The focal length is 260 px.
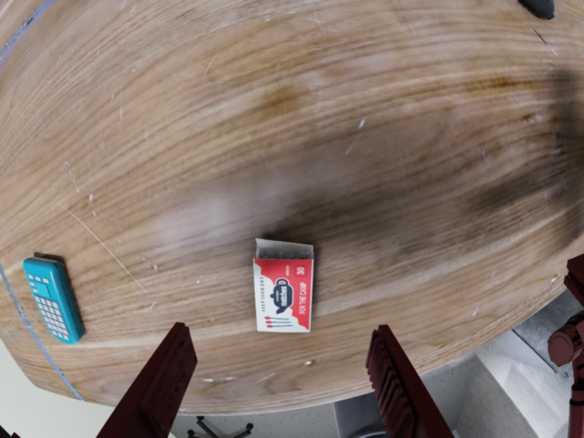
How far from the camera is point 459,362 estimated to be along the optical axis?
128.1cm

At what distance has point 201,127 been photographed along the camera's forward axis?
0.14m

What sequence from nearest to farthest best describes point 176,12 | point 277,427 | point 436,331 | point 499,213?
point 176,12
point 499,213
point 436,331
point 277,427

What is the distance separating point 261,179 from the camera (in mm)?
148

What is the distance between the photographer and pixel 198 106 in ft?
0.45

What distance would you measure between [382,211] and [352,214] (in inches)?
0.78

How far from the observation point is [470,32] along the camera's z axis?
0.12 metres

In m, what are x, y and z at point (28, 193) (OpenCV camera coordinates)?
(-0.250, -0.024, 0.149)

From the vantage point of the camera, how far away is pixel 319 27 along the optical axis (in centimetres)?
12.4

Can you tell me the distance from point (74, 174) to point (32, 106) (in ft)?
0.32

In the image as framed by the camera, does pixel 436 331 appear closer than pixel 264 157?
No

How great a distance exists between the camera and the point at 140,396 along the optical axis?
0.174 ft

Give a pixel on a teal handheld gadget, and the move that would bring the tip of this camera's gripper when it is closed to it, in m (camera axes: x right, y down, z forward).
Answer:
(48, 288), offset (-0.218, 0.011, 0.058)

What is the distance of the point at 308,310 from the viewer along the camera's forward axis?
154mm

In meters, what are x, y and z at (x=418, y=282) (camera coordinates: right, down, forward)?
(0.090, 0.045, 0.164)

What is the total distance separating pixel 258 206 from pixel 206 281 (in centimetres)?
6.4

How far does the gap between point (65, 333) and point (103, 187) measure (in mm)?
159

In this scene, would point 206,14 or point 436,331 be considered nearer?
point 206,14
